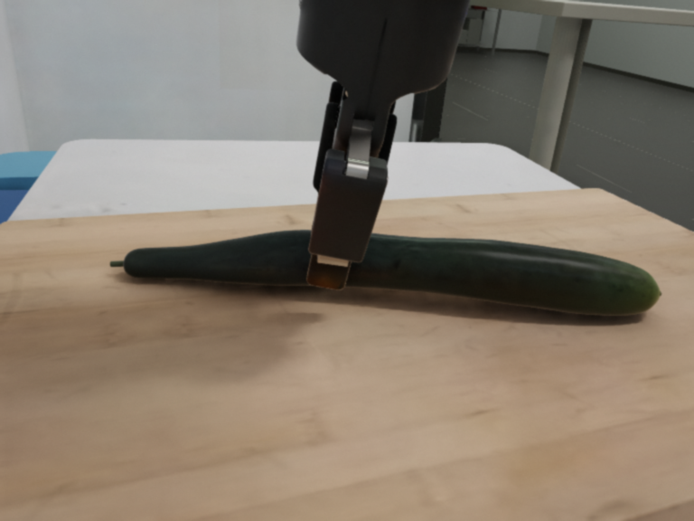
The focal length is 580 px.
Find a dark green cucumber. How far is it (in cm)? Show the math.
Location: (553, 277)
Opposite edges: (501, 302), (508, 241)
Size in the image = √((508 - 501)² + (302 - 241)²) = 61 px
Real size ≈ 3.8 cm
Distance from the camera = focal length × real size / size in the image = 580 × 3.8 / 61 = 36.1 cm
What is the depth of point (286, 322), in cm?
33.6
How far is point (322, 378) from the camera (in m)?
0.292
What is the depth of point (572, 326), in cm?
35.6
